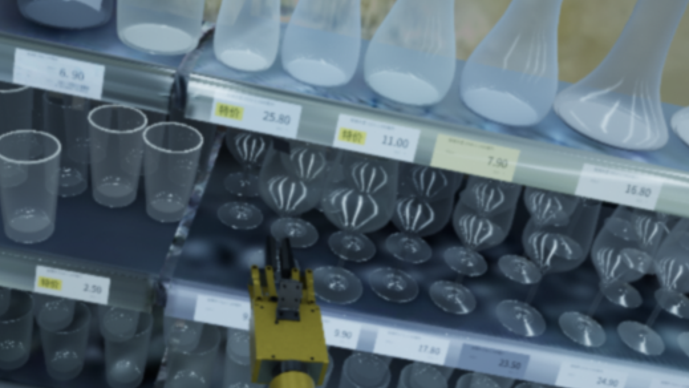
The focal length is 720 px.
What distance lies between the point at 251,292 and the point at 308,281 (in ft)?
0.246

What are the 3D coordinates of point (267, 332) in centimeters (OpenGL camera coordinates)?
(-8.9, -15.9, -82.1)

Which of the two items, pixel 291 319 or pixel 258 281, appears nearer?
pixel 291 319

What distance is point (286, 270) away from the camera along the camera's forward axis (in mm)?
943

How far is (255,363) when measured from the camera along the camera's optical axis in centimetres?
78.9

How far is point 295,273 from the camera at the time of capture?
0.929m

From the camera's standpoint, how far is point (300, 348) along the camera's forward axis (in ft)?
2.661

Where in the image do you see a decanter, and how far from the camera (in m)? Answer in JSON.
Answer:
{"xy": [627, 80], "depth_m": 0.823}

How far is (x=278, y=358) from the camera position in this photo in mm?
791

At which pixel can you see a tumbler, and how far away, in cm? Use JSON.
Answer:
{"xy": [429, 383], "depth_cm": 112.0}

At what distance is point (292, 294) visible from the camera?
85.6 centimetres

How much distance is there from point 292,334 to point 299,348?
0.077ft

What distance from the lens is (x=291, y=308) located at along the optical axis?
2.816ft

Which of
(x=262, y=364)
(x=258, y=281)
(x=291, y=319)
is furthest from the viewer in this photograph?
(x=258, y=281)

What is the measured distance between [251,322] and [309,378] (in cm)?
11.6

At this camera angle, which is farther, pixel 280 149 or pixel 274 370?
pixel 280 149

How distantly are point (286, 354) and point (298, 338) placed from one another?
3.0 cm

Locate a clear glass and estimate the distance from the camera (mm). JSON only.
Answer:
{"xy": [171, 142], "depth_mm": 1033}

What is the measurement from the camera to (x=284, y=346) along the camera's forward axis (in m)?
0.809

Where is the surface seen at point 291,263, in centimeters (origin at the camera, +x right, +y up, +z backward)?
(-7.1, -9.3, -95.1)
